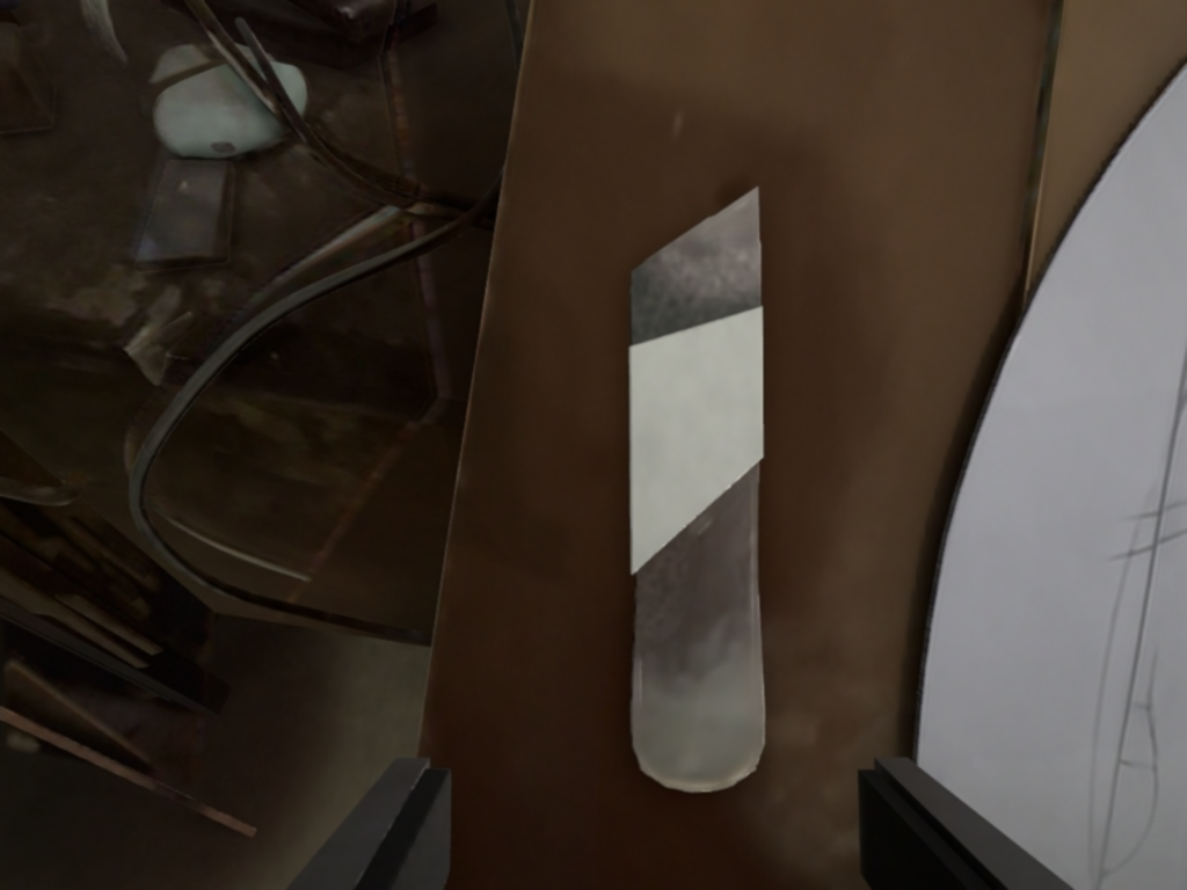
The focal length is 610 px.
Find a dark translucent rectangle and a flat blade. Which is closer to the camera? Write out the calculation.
Dark translucent rectangle: pixel (175, 241), depth ≈ 19.2 cm
Flat blade: pixel (687, 647), depth ≈ 14.5 cm
Depths: 14.5 < 19.2
Answer: flat blade
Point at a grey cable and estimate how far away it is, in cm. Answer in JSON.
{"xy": [174, 556], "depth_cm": 21.6}
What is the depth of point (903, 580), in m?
0.148
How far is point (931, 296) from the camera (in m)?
0.147
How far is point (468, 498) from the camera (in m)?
0.148
